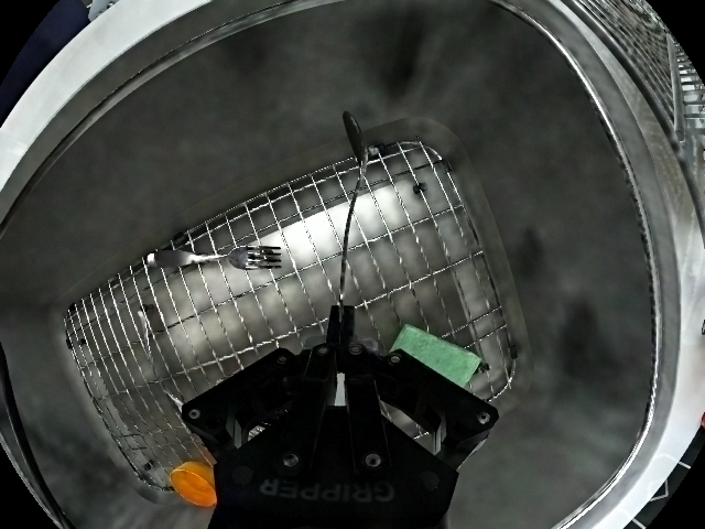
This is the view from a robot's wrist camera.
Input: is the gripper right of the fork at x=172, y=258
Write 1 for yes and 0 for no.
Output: 1
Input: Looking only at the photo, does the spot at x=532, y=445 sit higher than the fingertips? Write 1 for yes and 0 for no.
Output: 0
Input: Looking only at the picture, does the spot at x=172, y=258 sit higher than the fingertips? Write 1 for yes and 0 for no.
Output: 1
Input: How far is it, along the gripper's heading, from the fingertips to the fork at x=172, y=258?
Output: around 115 millimeters
